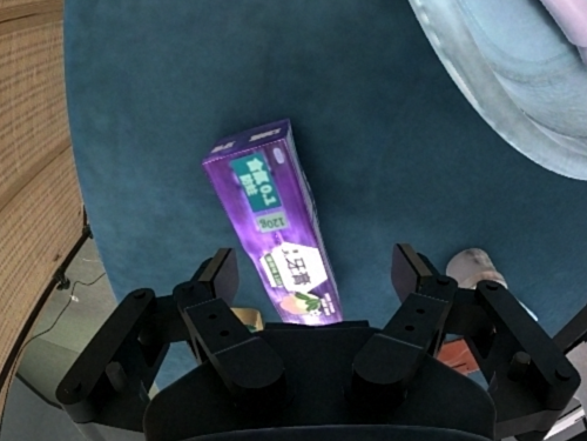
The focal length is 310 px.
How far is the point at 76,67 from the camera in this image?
18.2 centimetres

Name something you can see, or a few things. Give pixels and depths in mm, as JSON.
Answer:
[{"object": "small off-white jar", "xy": [465, 261], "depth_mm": 262}, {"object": "tube", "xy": [568, 14], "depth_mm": 110}, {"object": "purple toothpaste box", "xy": [289, 219], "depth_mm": 212}]

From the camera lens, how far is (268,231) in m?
0.22

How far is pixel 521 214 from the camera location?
9.60 inches

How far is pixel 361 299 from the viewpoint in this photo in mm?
323

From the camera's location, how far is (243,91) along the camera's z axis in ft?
0.65

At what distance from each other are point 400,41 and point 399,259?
140mm

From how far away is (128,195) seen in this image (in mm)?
253

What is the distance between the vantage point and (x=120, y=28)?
0.17 meters

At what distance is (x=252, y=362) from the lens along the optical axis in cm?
6.1

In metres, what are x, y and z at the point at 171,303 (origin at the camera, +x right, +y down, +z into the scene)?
(-0.046, 0.030, 0.107)

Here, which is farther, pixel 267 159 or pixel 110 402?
pixel 267 159

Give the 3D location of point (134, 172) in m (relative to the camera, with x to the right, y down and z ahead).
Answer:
(-0.134, -0.042, 0.239)

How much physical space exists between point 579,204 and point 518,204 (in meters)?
0.09

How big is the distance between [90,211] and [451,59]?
31.2 centimetres

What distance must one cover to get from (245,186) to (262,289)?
0.503 ft

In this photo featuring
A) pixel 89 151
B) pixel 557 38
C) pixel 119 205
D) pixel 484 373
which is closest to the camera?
pixel 484 373

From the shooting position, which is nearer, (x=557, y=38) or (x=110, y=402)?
(x=110, y=402)
